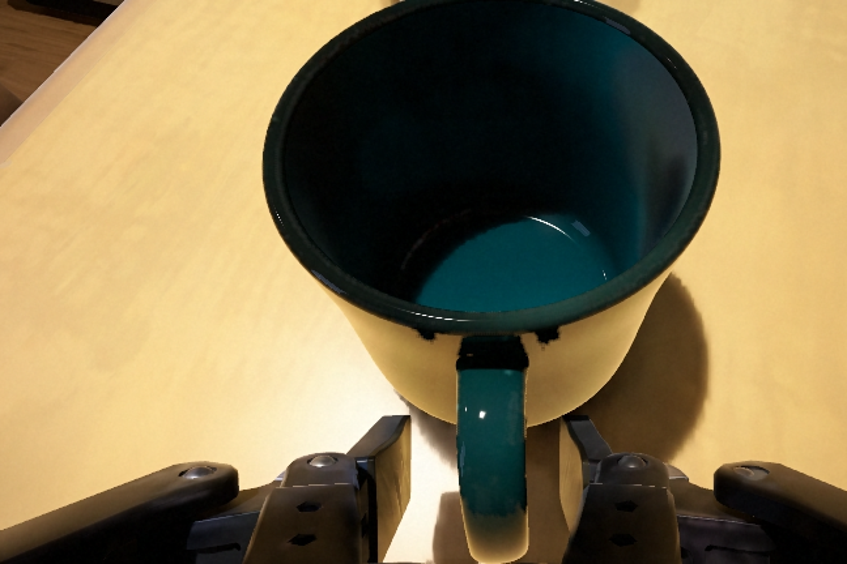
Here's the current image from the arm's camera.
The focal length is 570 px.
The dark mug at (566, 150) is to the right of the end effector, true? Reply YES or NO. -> YES
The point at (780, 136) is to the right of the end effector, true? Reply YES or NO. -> YES
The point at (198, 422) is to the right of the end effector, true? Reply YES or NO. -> NO
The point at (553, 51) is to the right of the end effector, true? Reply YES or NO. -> YES
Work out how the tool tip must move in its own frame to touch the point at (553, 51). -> right: 19 mm / up: 110 mm / forward: 22 mm
